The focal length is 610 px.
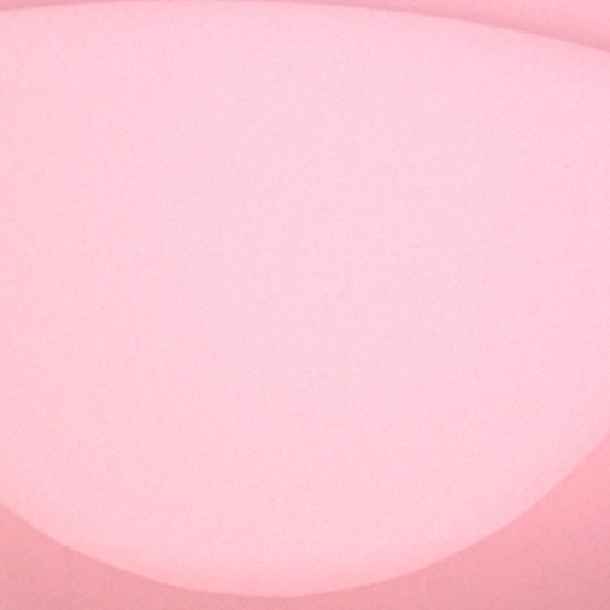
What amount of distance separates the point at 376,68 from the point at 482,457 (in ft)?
0.160

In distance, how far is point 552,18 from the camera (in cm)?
7.5

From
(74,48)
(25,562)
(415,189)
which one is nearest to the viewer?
(25,562)

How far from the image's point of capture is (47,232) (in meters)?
0.031

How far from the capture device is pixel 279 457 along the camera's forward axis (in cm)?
2.0

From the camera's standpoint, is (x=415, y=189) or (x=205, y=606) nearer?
(x=205, y=606)

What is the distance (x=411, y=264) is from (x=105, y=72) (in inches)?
1.50

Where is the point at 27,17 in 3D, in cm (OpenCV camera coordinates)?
(-3.2, -3.3, 7.1)

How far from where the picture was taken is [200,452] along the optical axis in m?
0.020

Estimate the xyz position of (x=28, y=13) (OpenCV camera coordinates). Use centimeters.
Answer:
(-3.2, -3.4, 7.3)

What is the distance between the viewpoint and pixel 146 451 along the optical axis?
20mm

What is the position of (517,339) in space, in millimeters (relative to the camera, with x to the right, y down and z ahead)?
(9, 1, 25)

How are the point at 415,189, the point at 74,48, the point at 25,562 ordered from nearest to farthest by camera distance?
the point at 25,562 < the point at 415,189 < the point at 74,48

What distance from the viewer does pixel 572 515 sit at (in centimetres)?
1.7

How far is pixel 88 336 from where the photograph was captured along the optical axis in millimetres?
24

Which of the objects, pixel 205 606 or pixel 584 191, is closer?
pixel 205 606

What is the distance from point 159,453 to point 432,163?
1.10 inches

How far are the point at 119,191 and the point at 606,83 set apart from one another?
0.049 m

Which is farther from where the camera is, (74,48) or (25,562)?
(74,48)

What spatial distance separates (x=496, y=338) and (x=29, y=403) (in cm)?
1.8

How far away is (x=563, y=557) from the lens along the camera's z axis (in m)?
0.017

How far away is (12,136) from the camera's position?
41 mm
